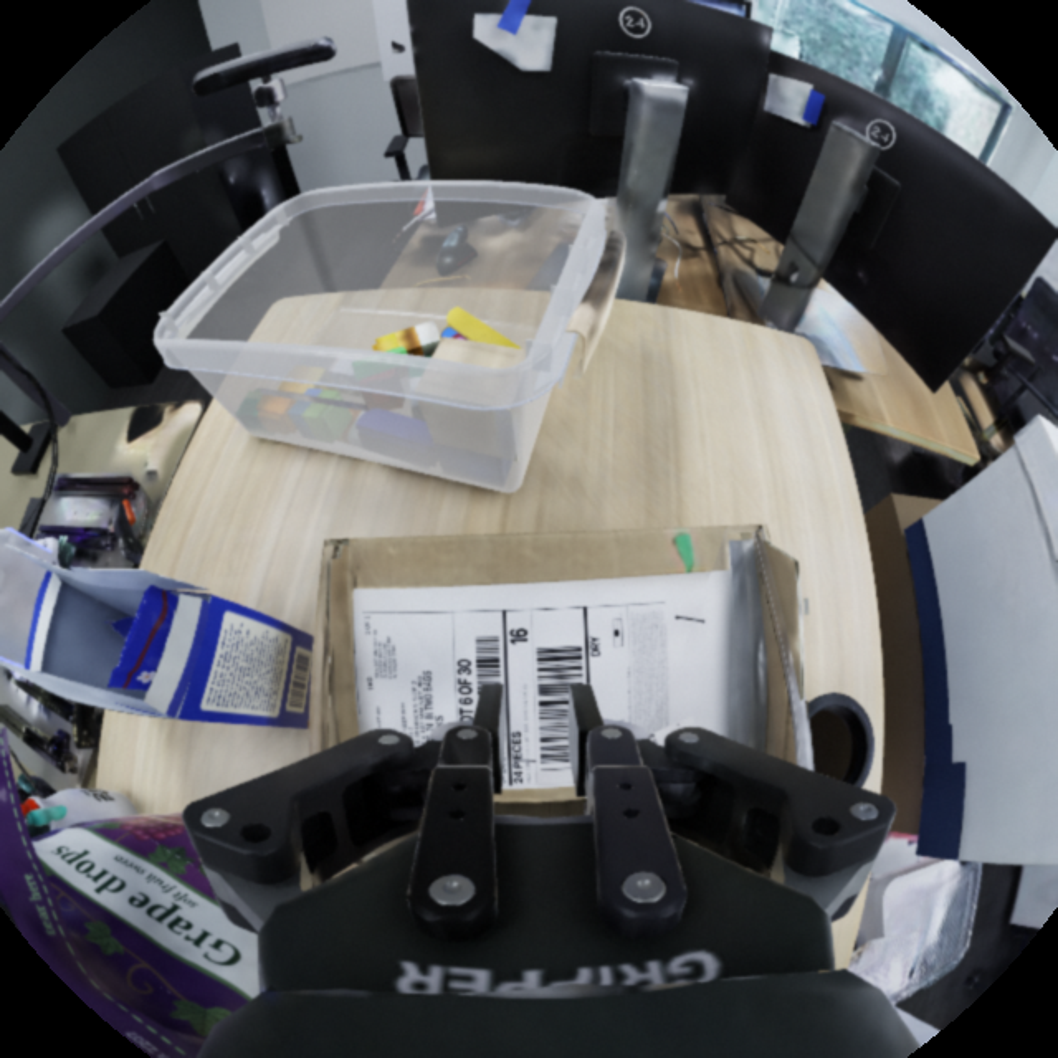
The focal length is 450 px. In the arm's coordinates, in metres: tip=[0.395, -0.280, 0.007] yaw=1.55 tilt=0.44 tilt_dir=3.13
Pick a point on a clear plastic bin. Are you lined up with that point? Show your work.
Clear plastic bin: at (283, 285)
Going straight down, the gripper lands at: (534, 713)
Offset right in the picture: about -0.249 m
Offset up in the picture: about 0.366 m
Picture right, in the arm's axes = (cos(yaw), sin(yaw)) = (cos(1.55), sin(1.55)) = (0.021, 1.000)
Picture up, in the arm's axes = (-sin(yaw), cos(yaw)) = (-1.000, 0.021)
Move = offset right * picture right + offset up * picture up = -0.249 * (0.021, 1.000) + 0.366 * (-1.000, 0.021) = (-0.371, -0.241) m
Goal = tip + move = (0.395, -0.280) + (-0.371, -0.241) = (0.024, -0.521) m
Distance to move = sqrt((-0.371)^2 + (-0.241)^2) = 0.442 m
Lined up (within 0.02 m)? 0.442 >= 0.02, so no
